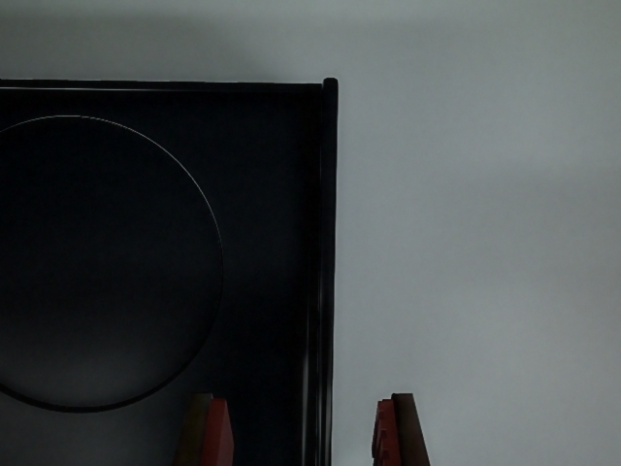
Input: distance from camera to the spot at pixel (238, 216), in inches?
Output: 5.9 in
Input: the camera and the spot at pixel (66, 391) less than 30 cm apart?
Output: yes
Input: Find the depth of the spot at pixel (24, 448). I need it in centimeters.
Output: 15.7 cm
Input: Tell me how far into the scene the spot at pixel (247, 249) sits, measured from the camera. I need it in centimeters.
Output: 15.1 cm
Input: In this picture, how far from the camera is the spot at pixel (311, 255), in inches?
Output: 5.9 in
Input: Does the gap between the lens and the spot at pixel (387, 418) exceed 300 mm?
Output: no
